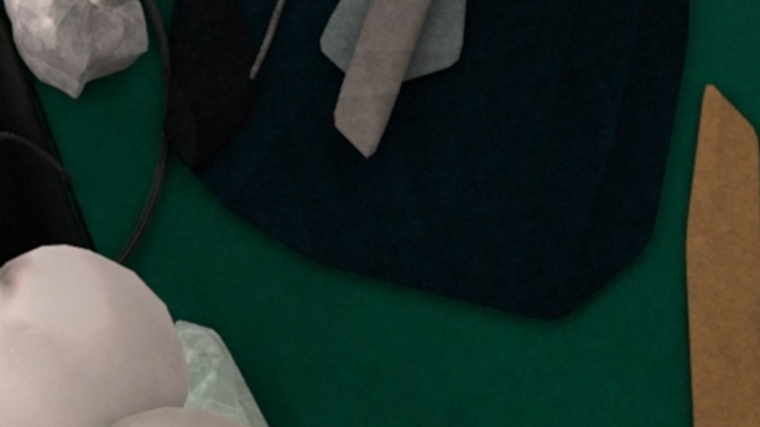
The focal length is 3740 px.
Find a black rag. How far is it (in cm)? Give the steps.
Pixel: (192, 109)
Opposite edges: (177, 47), (254, 59)
Span in pixels = √((254 − 177)² + (59 − 47)²) = 78 px
True span ≈ 5.2 cm
Depth = focal length × true span / span in pixels = 3740 × 5.2 / 78 = 249.3 cm
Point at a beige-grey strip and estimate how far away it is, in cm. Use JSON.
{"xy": [394, 41], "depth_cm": 244.2}
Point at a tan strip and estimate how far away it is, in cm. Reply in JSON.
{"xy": [733, 197], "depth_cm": 243.5}
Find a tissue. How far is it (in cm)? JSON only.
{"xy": [50, 10], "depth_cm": 241.2}
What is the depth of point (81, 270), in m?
1.56
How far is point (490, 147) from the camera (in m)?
2.44
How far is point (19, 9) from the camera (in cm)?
241.5
